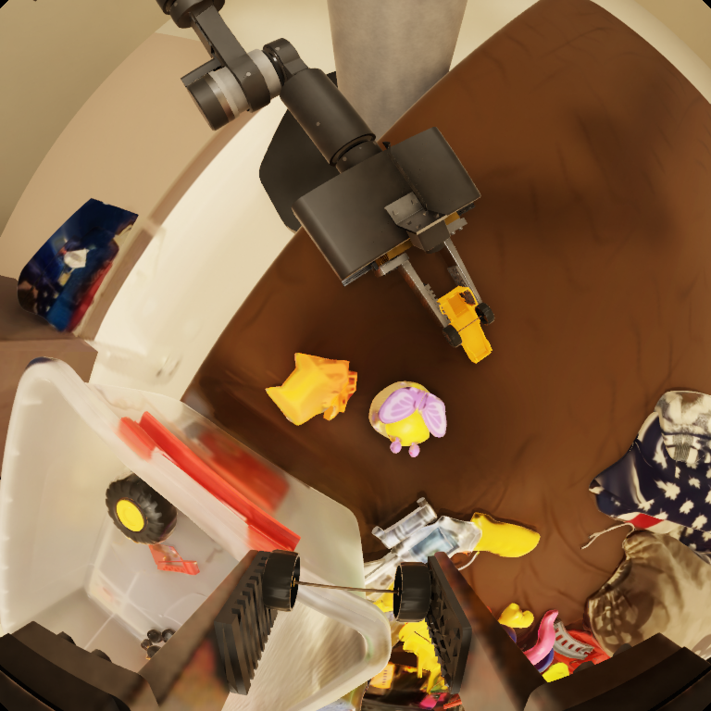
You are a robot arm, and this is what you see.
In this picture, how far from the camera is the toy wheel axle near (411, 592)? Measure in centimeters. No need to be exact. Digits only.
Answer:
7
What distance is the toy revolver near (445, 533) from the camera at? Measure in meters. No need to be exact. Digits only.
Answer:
0.29
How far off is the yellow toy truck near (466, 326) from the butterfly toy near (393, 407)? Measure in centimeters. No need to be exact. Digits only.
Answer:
9
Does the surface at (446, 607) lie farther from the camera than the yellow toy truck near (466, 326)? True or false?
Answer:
False
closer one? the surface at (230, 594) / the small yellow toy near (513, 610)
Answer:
surface at (230, 594)
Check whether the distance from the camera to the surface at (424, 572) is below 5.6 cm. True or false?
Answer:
False
